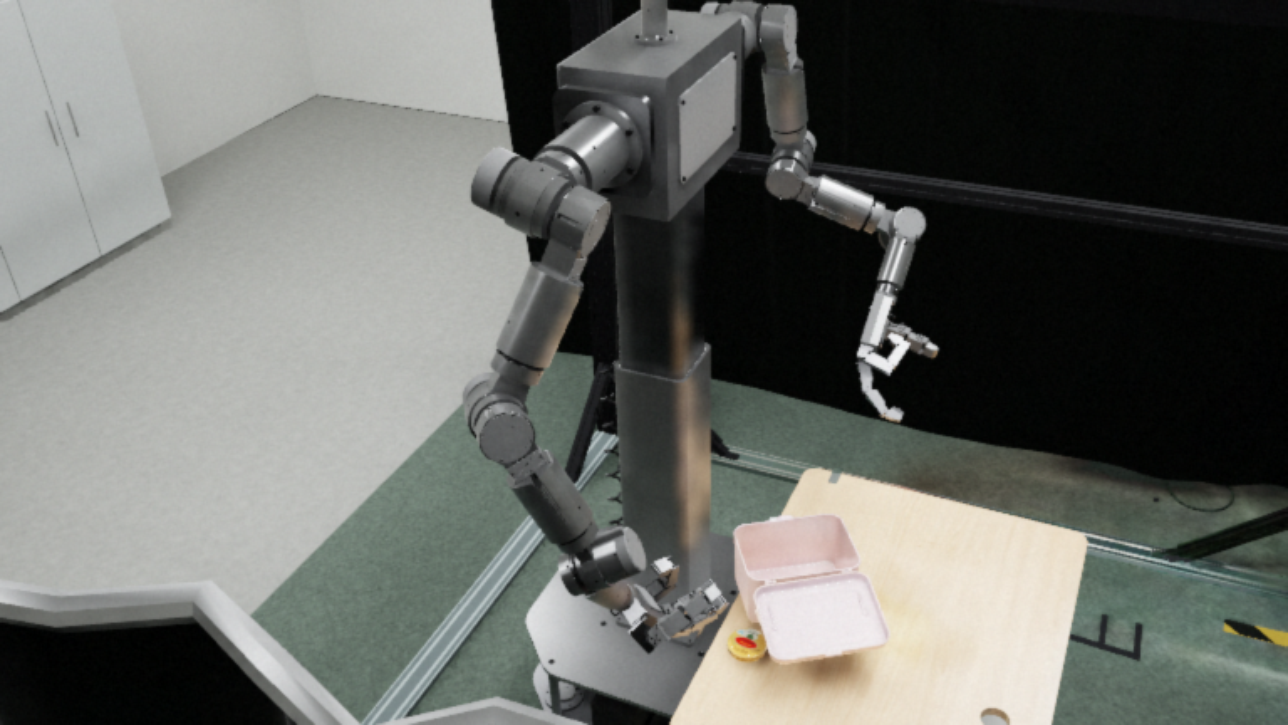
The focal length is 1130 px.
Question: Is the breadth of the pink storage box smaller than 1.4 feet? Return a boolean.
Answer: True

